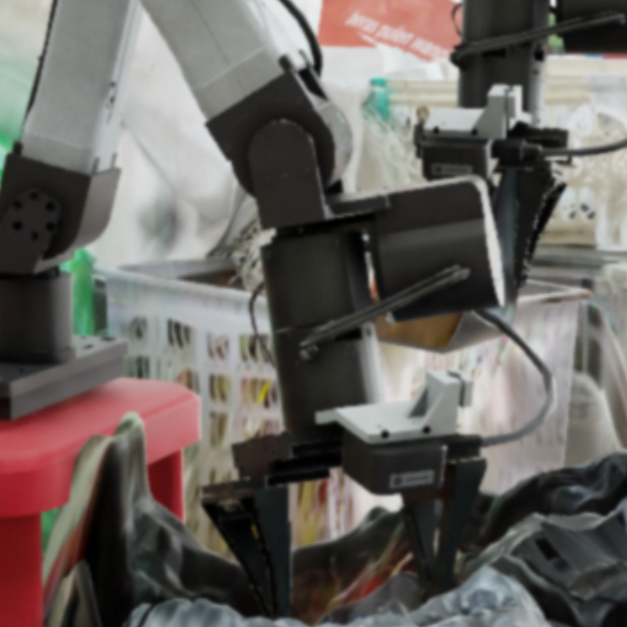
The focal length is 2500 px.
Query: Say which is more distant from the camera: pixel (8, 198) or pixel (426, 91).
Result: pixel (426, 91)
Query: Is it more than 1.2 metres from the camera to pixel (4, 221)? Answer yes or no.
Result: yes
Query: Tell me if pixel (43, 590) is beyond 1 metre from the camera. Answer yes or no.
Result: yes
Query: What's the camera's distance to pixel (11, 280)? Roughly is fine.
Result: 1.7 metres
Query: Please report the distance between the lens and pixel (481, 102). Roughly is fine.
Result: 1.6 metres
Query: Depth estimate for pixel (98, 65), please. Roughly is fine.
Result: 1.7 metres
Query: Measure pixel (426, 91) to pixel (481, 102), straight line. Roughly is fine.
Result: 0.8 metres
